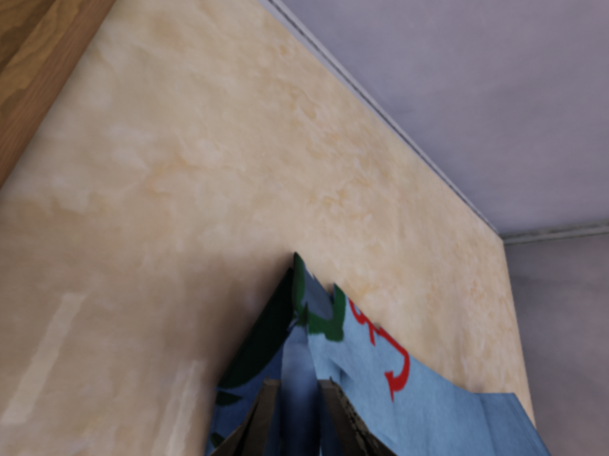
Question: Work out how far the point at [329, 429] is from the camera's viewpoint. Give it in millimetres. Just the number.
Answer: 71

Question: Figure out the depth difference between the point at [382, 368] and the closer point at [35, 97]
Give it in millimetres. Just the number.
Answer: 127

Question: Given 900mm, is the point at [592, 232] nearer the camera than that? Answer yes or no.
Answer: Yes.

Question: Quick one: how much further out is the point at [82, 7] than the point at [283, 395]? Give it in millimetres. Just the number.
Answer: 29

Question: What depth does the camera see the point at [40, 75] at? Give it in millimetres. Just the number.
Answer: 107

Question: Quick check: how far is the point at [382, 368] from the point at [82, 7]? Give it in millimetres. Just the number.
Answer: 309

Question: I'd like to know the distance between the point at [40, 75] and the point at [283, 395]. Give it in millimetres. Just the number.
Answer: 161

